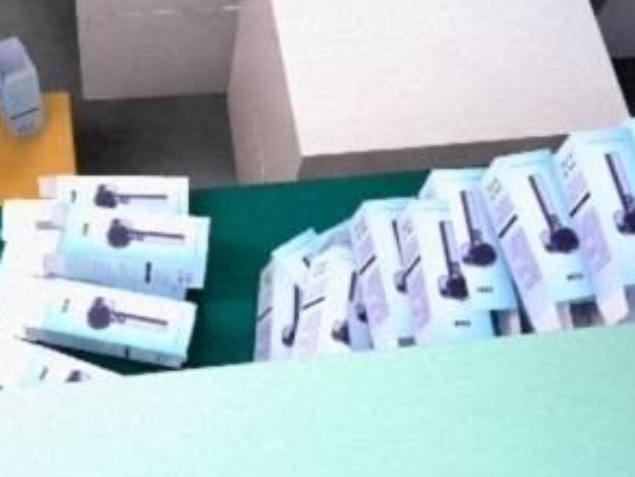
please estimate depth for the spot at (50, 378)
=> 111 centimeters.
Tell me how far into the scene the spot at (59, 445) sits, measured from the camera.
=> 62 centimeters.
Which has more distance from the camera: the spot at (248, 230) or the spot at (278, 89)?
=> The spot at (278, 89).
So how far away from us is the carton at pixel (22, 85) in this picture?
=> 153 centimeters.
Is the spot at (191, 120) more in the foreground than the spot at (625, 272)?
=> Nope.
